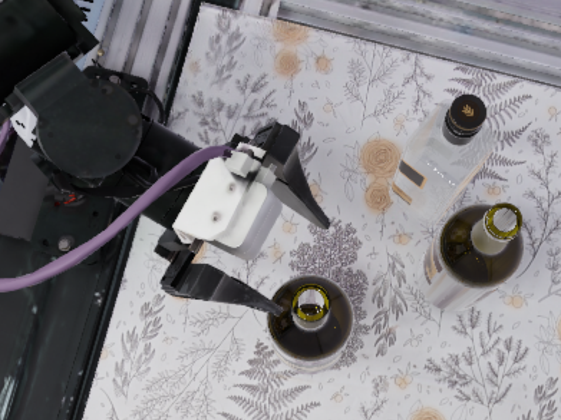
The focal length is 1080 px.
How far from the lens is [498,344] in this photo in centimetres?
108.0

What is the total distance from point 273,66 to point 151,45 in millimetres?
131

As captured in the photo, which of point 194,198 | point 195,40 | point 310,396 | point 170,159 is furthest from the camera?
point 195,40

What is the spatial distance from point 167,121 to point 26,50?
485mm

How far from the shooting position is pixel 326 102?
3.729ft

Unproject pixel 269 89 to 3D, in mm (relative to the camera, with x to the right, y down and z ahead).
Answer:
(-12, -127, 1141)

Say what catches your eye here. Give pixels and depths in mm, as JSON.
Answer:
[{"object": "dark wine bottle", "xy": [313, 304], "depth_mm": 1077}, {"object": "clear glass bottle", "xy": [442, 161], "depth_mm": 913}]

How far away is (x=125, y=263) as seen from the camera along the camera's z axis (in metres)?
1.117

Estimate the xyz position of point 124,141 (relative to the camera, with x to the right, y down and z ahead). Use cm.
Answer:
(-8.8, -3.9, 61.2)

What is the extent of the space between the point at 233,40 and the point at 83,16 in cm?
48.3

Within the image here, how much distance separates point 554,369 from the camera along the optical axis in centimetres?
107.3

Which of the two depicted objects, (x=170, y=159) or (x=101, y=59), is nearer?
(x=170, y=159)

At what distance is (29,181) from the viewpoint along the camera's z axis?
1.105 m

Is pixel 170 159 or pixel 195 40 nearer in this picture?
pixel 170 159

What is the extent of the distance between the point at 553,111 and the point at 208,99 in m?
0.364

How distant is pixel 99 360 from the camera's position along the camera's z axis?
108.5cm

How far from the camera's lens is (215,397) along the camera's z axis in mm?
1075

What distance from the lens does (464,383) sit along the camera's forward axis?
1072 mm
